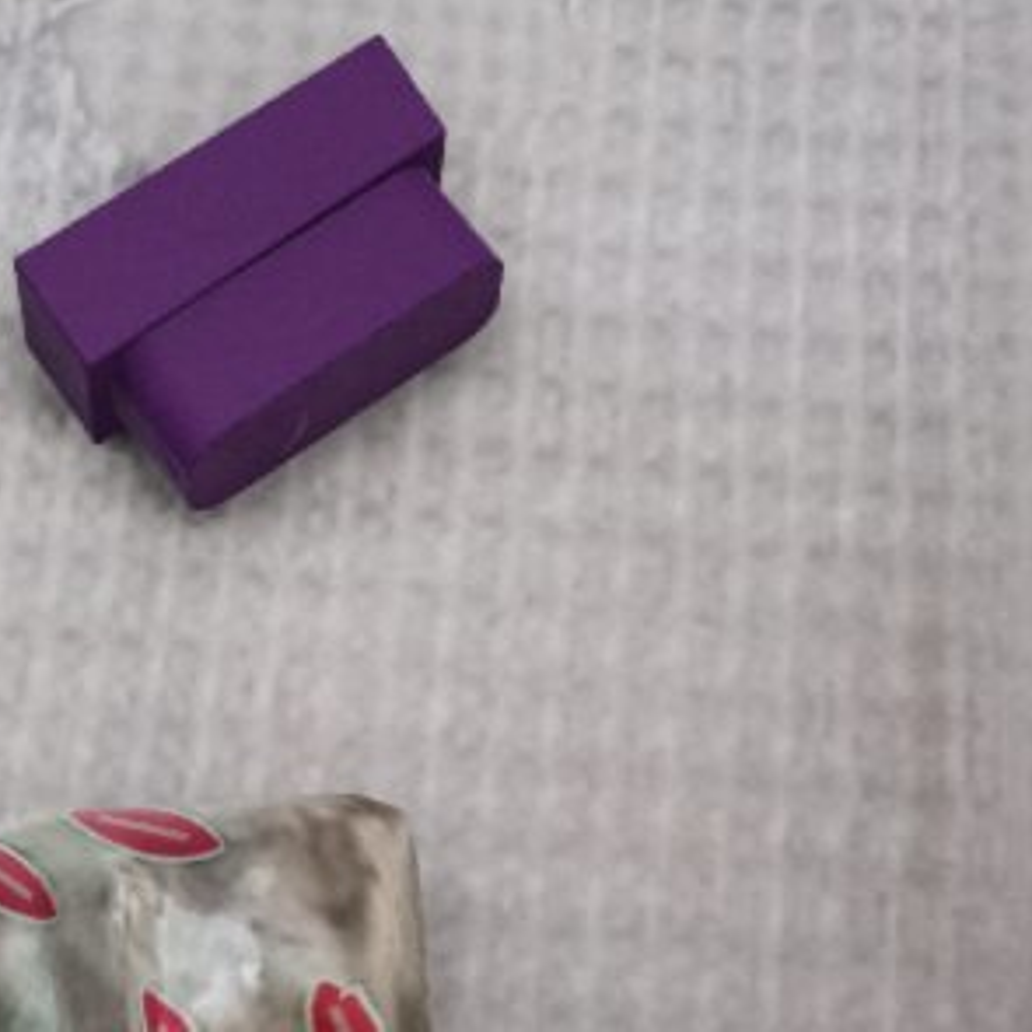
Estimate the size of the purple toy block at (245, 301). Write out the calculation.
Physical span ≈ 6.1 cm
Opposite edges: (70, 411), (440, 180)
Span in the image = sqrt((440 - 70)^2 + (411 - 180)^2) = 436 px
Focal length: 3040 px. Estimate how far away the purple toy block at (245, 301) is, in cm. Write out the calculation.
Depth = focal length * physical span / span in the image = 3040 * 6.1 / 436 = 42.5 cm
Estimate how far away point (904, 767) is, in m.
0.420
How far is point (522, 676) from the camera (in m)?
0.423
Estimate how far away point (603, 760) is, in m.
0.419
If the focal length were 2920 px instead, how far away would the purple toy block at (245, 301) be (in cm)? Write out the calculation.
Depth = focal length * physical span / span in the image = 2920 * 6.1 / 436 = 40.9 cm
